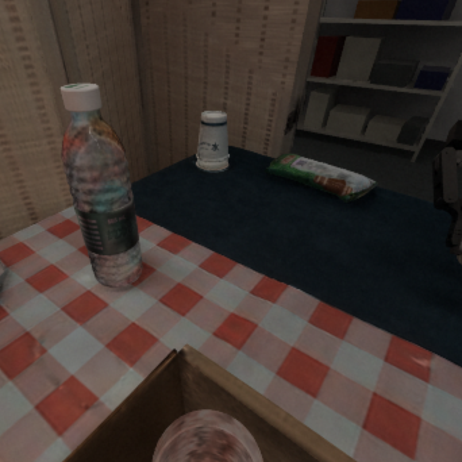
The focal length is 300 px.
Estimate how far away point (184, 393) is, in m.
0.221
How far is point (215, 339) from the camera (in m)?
0.326
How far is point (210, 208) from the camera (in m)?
0.539
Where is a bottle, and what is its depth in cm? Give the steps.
Pixel: (101, 234)
Edges: (81, 112), (128, 284)
Size in pixels = √((128 − 81)² + (284 − 112)²) = 178 px
Physical size ≈ 19.6 cm
Depth = focal length × physical size ÷ size in pixels = 300 × 19.6 ÷ 178 = 33.0 cm
